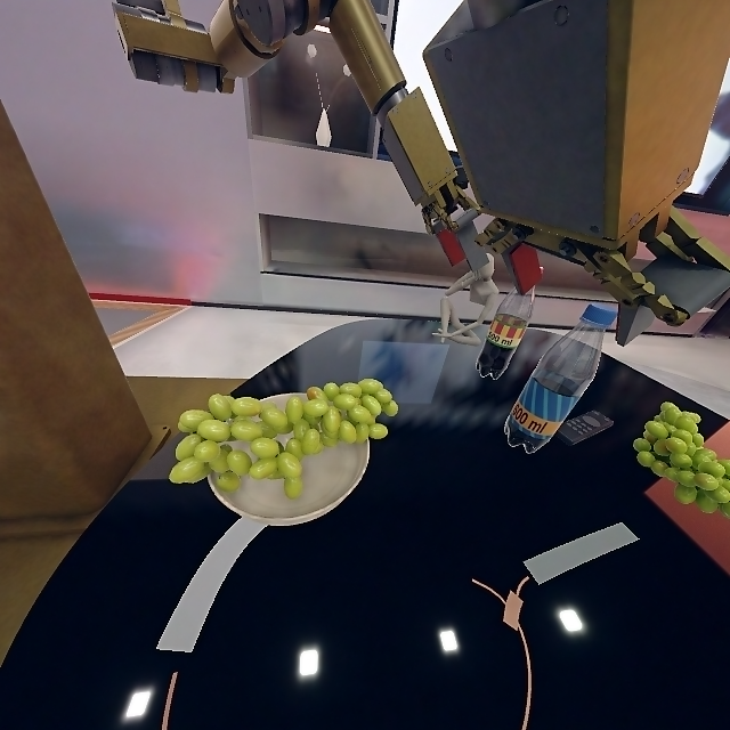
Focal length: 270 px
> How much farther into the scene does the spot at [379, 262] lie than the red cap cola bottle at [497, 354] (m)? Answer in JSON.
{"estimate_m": 1.321}
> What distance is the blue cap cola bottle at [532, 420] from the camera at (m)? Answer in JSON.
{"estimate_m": 0.386}
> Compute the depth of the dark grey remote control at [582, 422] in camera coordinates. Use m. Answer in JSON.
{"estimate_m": 0.484}
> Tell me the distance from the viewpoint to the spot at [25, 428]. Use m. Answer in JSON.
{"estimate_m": 0.267}
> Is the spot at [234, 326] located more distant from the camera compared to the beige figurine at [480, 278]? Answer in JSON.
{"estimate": true}
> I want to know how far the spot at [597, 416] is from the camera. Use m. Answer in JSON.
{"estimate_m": 0.504}
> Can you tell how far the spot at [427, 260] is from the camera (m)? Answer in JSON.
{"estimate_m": 1.904}
